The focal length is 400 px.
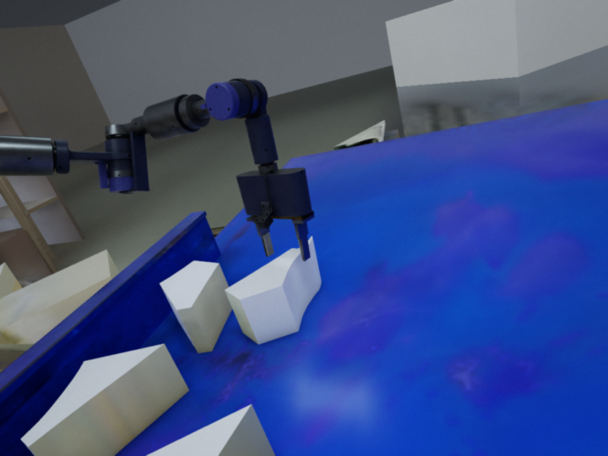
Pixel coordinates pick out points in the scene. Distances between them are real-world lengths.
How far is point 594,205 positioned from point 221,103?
830mm

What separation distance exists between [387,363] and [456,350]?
0.363 feet

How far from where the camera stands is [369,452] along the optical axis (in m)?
0.513

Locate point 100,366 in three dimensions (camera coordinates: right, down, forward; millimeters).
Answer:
(-336, 228, 654)

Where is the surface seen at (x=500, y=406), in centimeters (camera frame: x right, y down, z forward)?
(25.8, 23.5, 52.1)

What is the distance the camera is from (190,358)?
2.581 feet

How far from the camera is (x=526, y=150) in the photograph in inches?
49.82

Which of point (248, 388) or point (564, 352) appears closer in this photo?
point (564, 352)

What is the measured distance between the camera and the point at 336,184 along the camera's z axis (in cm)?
146.8

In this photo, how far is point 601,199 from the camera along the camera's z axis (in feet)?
2.942

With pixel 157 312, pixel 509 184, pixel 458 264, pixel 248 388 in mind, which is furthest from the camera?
pixel 509 184

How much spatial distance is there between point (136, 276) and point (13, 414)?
0.323m

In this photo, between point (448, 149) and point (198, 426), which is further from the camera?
point (448, 149)

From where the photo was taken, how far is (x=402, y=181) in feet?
4.323

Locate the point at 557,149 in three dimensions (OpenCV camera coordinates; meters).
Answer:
(0.771, -0.237, 1.204)

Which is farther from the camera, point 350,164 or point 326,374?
point 350,164

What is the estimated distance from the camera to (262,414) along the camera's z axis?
0.614m

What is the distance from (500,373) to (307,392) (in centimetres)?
28.7

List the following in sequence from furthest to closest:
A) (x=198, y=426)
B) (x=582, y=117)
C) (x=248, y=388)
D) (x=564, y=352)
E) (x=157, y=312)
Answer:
(x=582, y=117) > (x=157, y=312) > (x=248, y=388) > (x=198, y=426) > (x=564, y=352)

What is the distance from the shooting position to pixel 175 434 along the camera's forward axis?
0.626m

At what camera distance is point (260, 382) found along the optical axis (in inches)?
26.66

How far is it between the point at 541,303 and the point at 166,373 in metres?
0.641

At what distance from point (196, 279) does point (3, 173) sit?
40.9cm
